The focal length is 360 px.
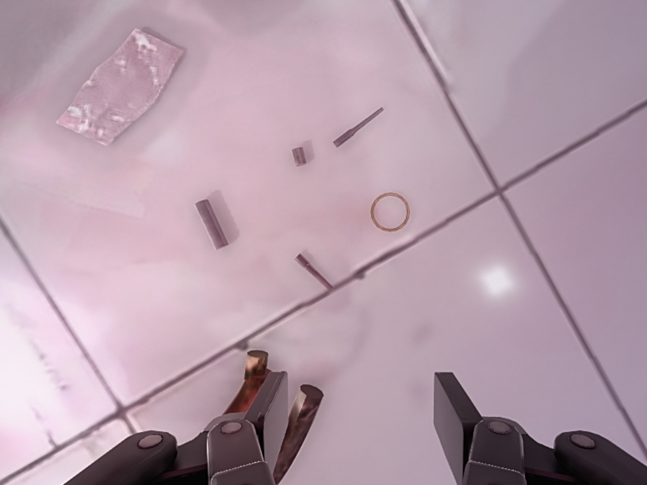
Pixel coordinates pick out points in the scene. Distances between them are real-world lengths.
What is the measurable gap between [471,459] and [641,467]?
3.7cm

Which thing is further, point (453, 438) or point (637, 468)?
point (453, 438)

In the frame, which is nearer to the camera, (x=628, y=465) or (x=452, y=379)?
(x=628, y=465)

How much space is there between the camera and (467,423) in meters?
0.102

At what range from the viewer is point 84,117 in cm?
24.9

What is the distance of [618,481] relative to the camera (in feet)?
0.238

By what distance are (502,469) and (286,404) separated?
0.085 meters

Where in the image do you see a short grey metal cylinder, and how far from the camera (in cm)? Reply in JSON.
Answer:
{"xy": [204, 213], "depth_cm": 24.0}

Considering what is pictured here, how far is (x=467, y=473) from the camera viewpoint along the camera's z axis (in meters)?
0.072

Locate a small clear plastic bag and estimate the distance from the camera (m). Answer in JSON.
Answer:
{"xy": [102, 120], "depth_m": 0.248}

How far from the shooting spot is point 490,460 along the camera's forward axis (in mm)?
81

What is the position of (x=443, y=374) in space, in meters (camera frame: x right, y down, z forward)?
(0.045, 0.049, 0.134)

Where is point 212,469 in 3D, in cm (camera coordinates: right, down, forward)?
(-2.4, 5.0, 8.4)

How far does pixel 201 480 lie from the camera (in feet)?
0.302

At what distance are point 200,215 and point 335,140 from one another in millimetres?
100

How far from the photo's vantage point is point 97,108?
9.76 inches

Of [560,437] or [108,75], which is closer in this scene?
[560,437]

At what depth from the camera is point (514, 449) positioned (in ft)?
0.276
